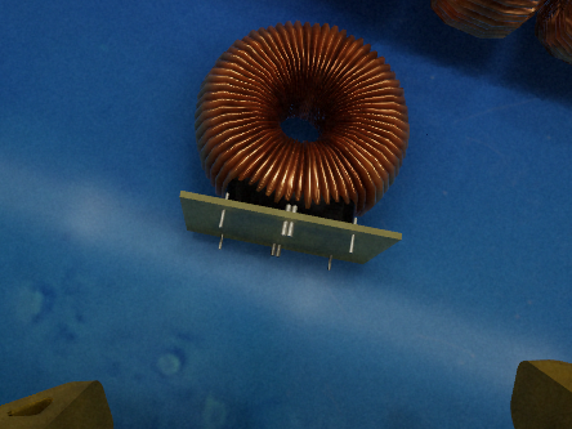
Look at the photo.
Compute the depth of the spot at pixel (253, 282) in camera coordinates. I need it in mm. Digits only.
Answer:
137
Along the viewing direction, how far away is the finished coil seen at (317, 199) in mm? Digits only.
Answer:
116
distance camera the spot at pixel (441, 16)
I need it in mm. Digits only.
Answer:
148
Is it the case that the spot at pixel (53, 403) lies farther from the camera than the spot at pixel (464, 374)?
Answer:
No
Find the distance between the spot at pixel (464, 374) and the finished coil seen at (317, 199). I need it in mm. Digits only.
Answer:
66
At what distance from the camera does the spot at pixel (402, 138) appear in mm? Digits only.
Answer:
126
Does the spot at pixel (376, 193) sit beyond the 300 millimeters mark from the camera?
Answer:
No
